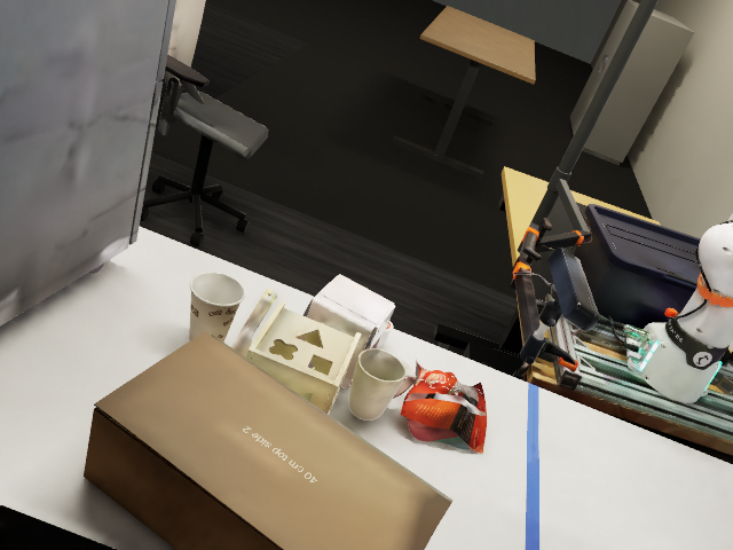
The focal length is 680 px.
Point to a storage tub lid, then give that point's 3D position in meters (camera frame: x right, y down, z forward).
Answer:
(678, 249), at (0.810, -0.066, 1.740)

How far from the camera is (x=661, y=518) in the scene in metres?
1.168

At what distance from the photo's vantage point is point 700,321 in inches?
52.82

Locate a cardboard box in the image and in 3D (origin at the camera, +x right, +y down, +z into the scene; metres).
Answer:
[255,462], at (-0.133, 0.226, 0.827)

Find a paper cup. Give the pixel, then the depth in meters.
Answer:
(215, 300), 1.186 meters

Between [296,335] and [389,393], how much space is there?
0.596 feet

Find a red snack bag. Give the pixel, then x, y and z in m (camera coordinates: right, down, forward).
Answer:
(430,406), at (0.107, 0.221, 1.142)

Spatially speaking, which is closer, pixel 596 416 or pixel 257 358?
pixel 257 358

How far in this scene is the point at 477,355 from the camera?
7.822 feet

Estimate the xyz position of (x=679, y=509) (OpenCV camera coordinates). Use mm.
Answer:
(562, 421, 1203)

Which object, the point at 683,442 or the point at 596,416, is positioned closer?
the point at 596,416

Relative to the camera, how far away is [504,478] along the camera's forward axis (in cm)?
113.0

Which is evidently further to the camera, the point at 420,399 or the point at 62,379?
the point at 420,399

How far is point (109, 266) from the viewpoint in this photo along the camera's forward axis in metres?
1.269

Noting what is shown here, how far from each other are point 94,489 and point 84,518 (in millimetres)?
43

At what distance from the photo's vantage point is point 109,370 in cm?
105.8

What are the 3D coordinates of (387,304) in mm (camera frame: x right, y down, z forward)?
(38, 52, 1195)

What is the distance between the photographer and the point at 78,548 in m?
0.783

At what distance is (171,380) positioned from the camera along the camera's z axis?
889 millimetres

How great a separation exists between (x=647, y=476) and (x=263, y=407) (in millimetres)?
776

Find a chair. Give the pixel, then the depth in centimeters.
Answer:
(247,149), 255.1 centimeters

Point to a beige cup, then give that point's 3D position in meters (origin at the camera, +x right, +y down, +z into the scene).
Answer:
[376,372], at (0.017, 0.168, 1.164)

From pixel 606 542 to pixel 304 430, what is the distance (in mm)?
556
